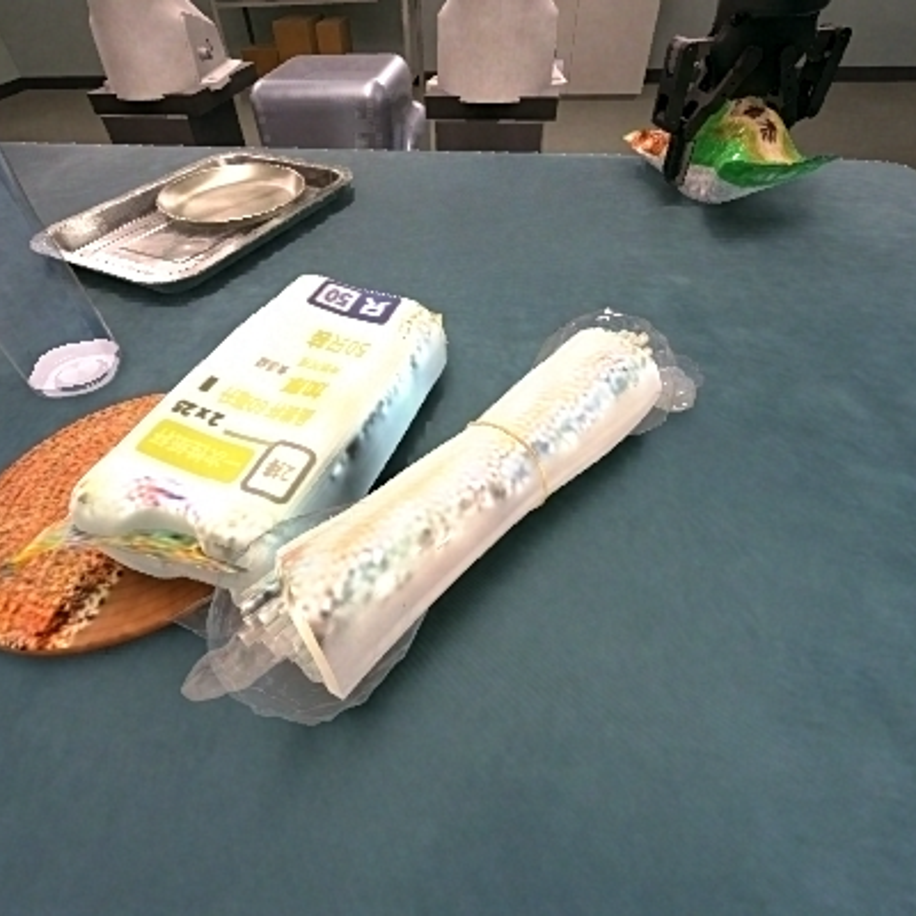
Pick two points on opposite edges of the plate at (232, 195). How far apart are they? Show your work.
Physical size ≈ 13.0 cm
Edge pixels: (155, 196), (297, 196)
Apparent size = 297 - 155 = 142 px
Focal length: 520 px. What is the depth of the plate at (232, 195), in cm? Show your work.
Distance = focal length × physical size / apparent size = 520 × 13.0 / 142 = 47.6 cm
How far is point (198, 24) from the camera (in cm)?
75.7
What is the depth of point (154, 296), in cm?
40.0
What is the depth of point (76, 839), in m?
0.167
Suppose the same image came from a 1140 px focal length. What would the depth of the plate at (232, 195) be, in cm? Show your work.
Distance = focal length × physical size / apparent size = 1140 × 13.0 / 142 = 104.4 cm
